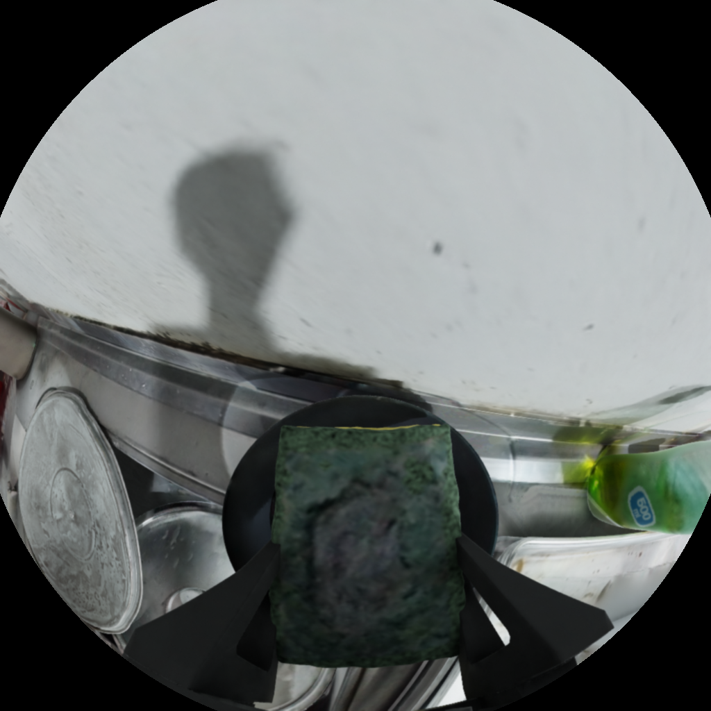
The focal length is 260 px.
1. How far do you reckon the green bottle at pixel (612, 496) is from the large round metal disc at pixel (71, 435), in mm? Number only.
564
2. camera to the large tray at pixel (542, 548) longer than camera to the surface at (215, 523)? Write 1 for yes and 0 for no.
0
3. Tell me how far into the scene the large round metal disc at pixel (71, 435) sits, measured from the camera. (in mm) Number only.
173
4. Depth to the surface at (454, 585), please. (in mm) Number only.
65
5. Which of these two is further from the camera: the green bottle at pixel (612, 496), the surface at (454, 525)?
green bottle at pixel (612, 496)
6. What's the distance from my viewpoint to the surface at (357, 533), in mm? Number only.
79
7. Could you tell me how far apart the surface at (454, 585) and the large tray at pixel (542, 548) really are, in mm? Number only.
114
